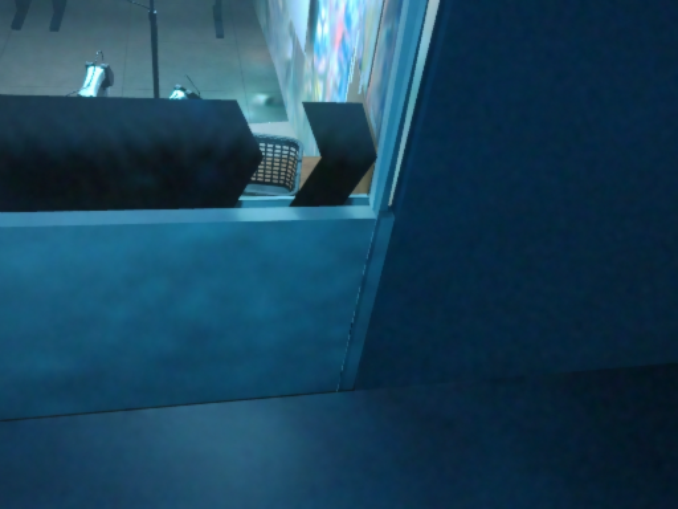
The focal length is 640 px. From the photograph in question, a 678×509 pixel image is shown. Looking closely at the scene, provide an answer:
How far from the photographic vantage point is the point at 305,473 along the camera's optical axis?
2774 millimetres

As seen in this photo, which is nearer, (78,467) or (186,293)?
(186,293)

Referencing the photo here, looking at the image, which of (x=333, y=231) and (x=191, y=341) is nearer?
(x=333, y=231)

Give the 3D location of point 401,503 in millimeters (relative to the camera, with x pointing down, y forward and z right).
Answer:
(1069, 2734, 271)

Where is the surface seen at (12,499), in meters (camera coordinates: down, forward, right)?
(0.974, 2.532, -1.301)

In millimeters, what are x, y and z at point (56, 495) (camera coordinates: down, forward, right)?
(971, 2566, -1142)

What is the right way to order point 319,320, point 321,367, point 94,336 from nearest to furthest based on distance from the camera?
1. point 94,336
2. point 319,320
3. point 321,367

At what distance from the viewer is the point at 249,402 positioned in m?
3.003

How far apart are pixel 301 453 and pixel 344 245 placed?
102.3 centimetres

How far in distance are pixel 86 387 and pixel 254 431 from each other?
2.485ft

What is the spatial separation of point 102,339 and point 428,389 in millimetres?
1577

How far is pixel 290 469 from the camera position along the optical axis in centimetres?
277.9

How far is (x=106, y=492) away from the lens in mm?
2600

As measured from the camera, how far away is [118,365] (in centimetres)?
267.3

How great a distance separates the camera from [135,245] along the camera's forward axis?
2250 millimetres

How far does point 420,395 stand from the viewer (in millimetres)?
3160

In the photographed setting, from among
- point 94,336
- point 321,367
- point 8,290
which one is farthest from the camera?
point 321,367

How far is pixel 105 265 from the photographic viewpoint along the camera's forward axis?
2.286m

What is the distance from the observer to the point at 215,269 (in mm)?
2403

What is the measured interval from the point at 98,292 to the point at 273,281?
2.143ft

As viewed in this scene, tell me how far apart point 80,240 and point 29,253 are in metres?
0.178

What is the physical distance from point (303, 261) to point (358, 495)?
106.5cm

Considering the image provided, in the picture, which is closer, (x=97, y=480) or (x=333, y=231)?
(x=333, y=231)
